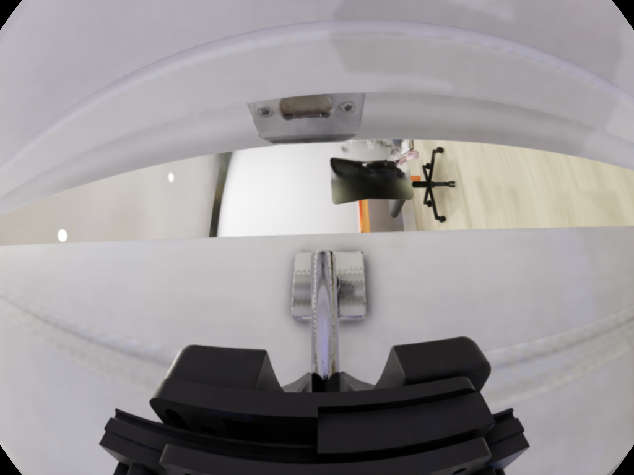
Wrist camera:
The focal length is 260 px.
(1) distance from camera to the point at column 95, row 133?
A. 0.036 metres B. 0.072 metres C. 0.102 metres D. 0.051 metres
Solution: C. 0.102 metres
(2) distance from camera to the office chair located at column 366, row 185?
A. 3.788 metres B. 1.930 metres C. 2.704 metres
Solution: B. 1.930 metres
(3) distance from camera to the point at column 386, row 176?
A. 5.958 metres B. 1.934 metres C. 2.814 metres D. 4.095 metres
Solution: B. 1.934 metres
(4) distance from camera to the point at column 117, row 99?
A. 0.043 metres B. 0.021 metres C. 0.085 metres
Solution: C. 0.085 metres
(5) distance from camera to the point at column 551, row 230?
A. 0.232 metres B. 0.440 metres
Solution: A. 0.232 metres
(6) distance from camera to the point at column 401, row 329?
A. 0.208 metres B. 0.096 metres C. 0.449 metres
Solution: A. 0.208 metres
